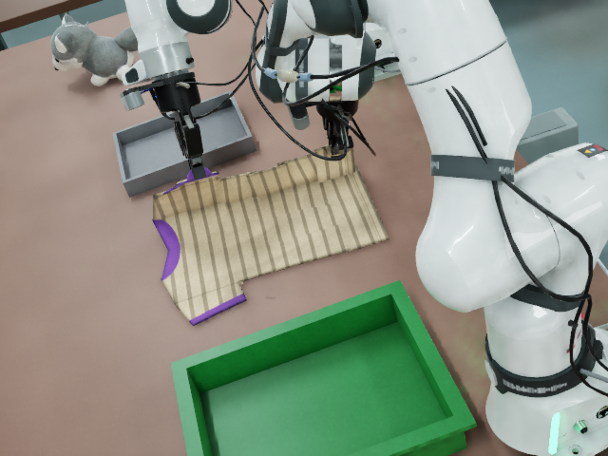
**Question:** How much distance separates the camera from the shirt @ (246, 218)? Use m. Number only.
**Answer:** 1.60

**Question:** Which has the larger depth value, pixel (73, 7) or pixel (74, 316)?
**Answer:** pixel (73, 7)

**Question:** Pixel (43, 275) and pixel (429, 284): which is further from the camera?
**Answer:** pixel (43, 275)

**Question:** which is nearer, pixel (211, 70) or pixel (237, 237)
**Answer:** pixel (237, 237)

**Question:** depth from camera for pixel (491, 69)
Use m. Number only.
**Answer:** 0.82

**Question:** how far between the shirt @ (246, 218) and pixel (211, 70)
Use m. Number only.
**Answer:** 0.62

